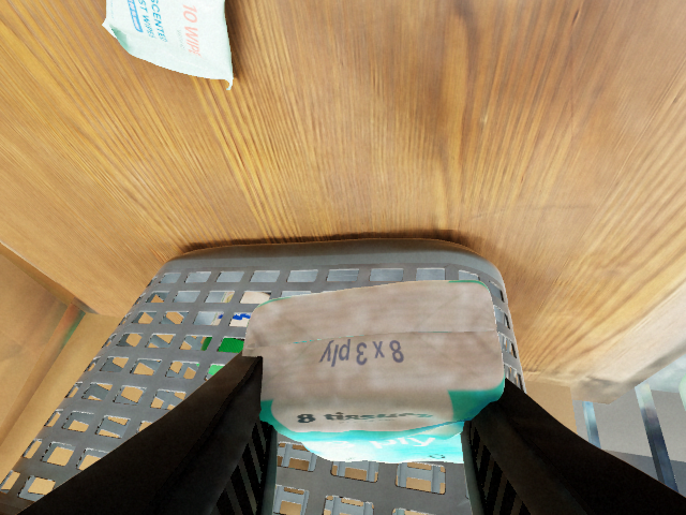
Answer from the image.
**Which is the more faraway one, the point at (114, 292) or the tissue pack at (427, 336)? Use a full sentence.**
Checking the point at (114, 292) against the tissue pack at (427, 336), the farther from the camera turns out to be the point at (114, 292).

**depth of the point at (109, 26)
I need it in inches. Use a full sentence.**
Looking through the camera, the point at (109, 26) is about 8.7 inches away.

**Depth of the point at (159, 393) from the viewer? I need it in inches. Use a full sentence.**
The scene depth at the point at (159, 393) is 16.9 inches.

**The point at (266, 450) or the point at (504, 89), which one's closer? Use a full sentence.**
Looking at the point at (504, 89) and the point at (266, 450), what sits nearer the lens is the point at (266, 450).

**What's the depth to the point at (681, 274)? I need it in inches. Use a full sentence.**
In camera coordinates, the point at (681, 274) has a depth of 12.4 inches.

